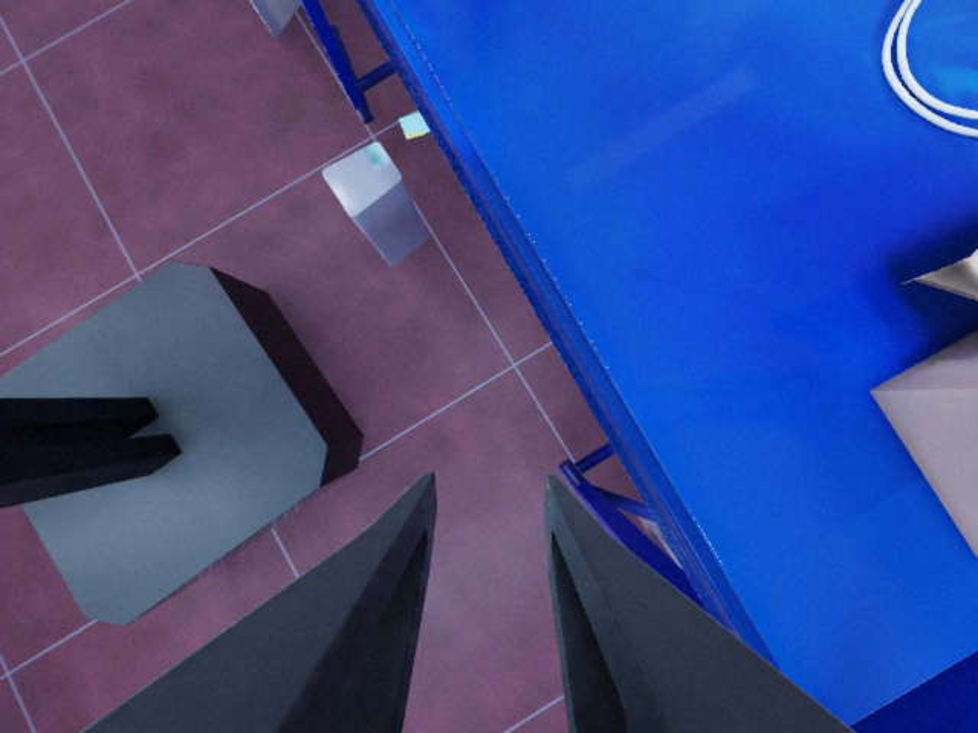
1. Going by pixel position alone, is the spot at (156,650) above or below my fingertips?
In the camera image, the spot at (156,650) is below the fingertips.
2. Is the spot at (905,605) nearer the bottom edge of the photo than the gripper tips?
Yes.
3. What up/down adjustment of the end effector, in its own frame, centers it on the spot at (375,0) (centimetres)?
Go 19.5 centimetres up.
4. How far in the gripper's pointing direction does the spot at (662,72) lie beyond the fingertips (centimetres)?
21.8 centimetres forward.
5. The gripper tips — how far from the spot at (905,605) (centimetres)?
That's about 27.6 centimetres.
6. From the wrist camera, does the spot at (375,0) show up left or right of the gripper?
Left.
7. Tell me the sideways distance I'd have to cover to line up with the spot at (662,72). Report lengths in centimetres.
10.7 centimetres right or so.
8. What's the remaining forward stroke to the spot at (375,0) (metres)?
The spot at (375,0): 0.246 metres.
